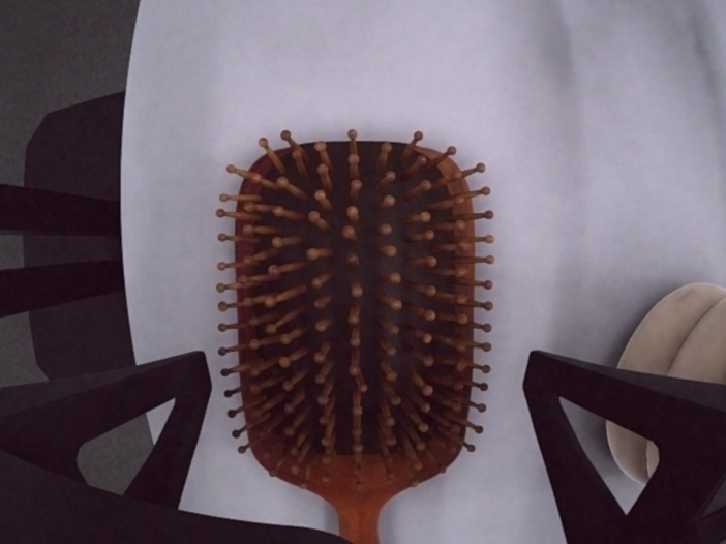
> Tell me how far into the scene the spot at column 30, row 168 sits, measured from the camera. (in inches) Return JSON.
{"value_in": 22.9}
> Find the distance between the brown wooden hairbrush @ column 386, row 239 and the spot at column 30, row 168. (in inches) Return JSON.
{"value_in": 34.9}
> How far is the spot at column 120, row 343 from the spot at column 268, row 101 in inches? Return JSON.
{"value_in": 26.2}
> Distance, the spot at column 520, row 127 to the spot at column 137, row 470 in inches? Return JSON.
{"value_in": 48.8}
